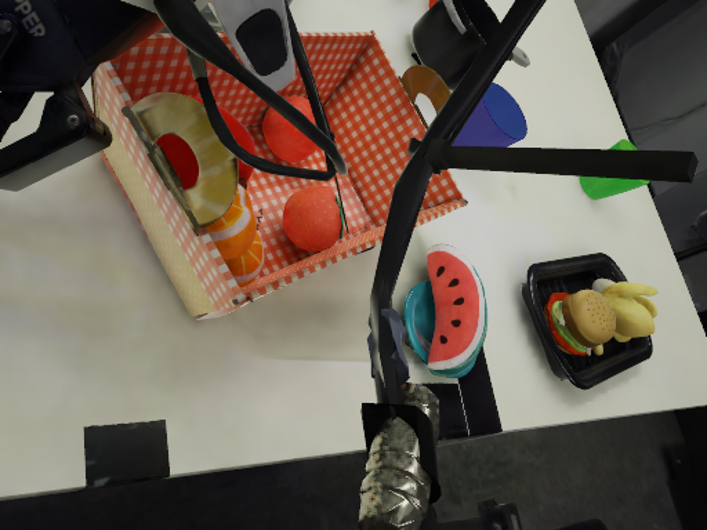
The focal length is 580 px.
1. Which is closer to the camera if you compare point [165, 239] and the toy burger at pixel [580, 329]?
point [165, 239]
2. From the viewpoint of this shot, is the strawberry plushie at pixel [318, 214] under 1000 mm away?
yes
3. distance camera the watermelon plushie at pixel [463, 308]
528 mm
